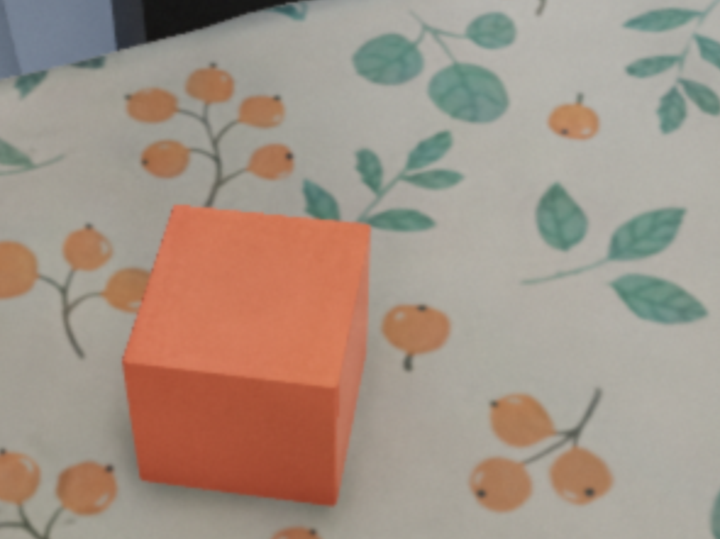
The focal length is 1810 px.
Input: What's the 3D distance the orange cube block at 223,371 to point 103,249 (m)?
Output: 0.141
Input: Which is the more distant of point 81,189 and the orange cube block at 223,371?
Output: point 81,189
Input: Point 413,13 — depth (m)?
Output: 0.784
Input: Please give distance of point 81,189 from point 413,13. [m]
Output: 0.169
